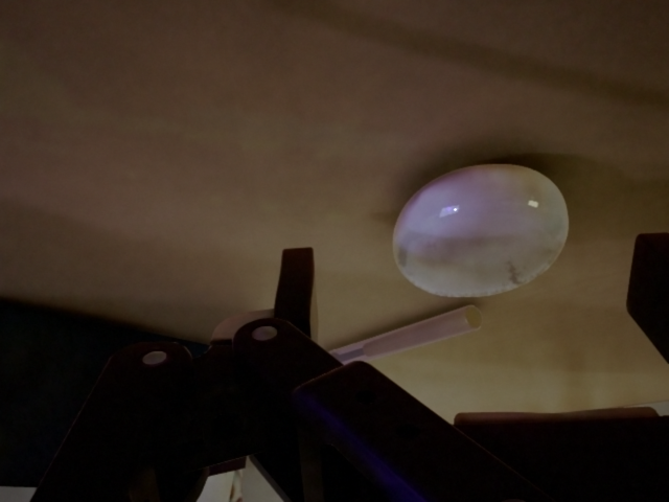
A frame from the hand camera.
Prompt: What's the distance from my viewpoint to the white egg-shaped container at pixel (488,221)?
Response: 13.5 centimeters

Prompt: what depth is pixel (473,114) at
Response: 12.6 centimeters

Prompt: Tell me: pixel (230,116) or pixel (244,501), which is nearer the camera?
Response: pixel (230,116)

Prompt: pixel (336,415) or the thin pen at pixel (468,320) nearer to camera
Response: pixel (336,415)

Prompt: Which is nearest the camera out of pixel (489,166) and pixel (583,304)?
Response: pixel (489,166)

